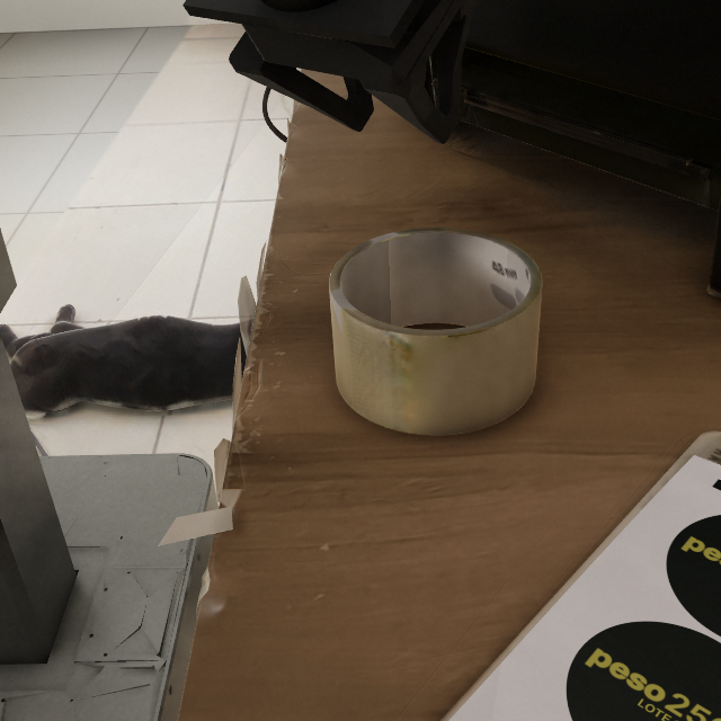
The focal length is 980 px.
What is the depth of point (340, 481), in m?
0.385
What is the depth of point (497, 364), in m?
0.391
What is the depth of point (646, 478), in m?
0.379
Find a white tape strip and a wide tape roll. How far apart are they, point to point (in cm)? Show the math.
White tape strip: at (185, 528), depth ≈ 36.4 cm
Wide tape roll: at (368, 323), depth ≈ 38.5 cm
Gap across the image ≈ 10.3 cm
Depth gap = 38.5 - 36.4 = 2.1 cm
Distance = √(gap across the image² + depth gap²) = √(10.3² + 2.1²) = 10.5 cm
